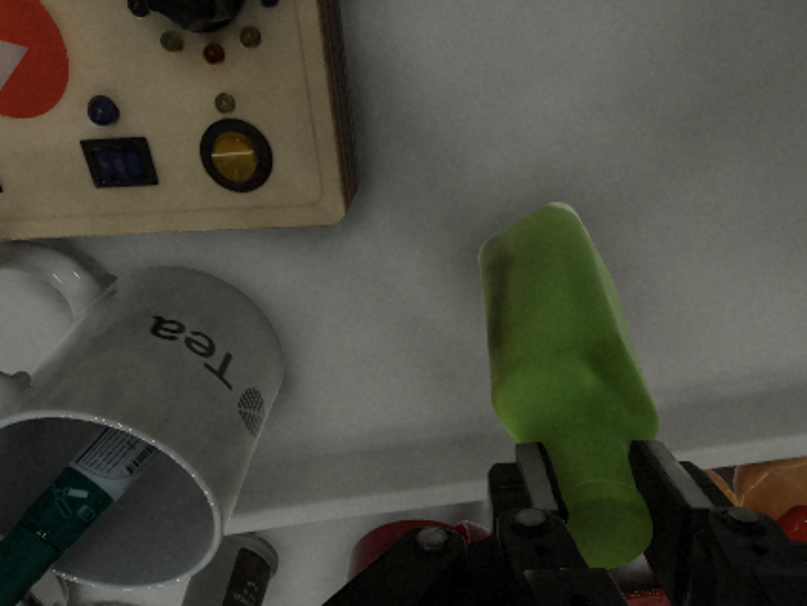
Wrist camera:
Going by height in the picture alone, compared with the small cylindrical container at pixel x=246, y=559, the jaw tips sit higher.
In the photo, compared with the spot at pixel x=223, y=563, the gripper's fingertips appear higher.
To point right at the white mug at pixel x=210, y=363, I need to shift 5 inches to the left and 0 inches up.
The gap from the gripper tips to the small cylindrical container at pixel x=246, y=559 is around 9 inches.
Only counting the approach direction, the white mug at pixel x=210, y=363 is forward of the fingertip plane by 3 inches.
